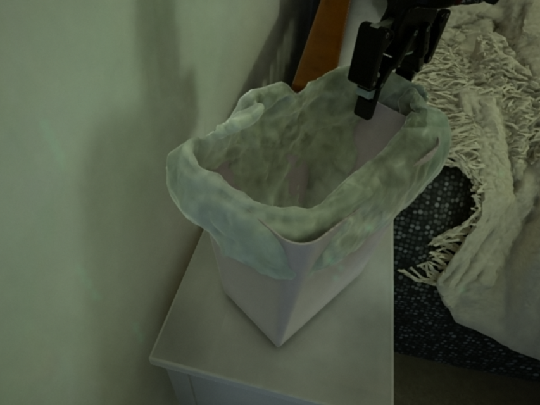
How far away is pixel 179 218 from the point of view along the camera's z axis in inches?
24.14

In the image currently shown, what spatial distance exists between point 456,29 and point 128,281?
3.353 ft

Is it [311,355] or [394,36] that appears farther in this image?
[311,355]

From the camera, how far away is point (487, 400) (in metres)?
1.175

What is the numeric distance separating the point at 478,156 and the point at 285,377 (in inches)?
20.80

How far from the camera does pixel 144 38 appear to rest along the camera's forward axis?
15.68 inches

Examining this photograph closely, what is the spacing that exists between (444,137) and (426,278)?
0.418 m

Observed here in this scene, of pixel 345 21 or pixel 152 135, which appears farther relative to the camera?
pixel 345 21

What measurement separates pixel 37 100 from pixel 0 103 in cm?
3.2

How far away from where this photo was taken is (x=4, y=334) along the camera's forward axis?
10.91 inches

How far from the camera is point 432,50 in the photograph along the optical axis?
0.460m

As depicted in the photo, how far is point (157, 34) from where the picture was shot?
1.391 feet

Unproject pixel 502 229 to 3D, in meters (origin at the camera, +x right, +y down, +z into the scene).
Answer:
(0.433, 0.050, 0.751)

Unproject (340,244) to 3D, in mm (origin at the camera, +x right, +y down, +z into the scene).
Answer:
(65, 39, 363)

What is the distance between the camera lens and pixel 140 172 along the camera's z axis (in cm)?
44.7

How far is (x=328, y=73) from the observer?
46.5 centimetres

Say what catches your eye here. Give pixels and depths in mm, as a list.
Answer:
- lined trash bin (307, 213): 334 mm

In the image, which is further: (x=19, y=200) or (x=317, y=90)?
(x=317, y=90)
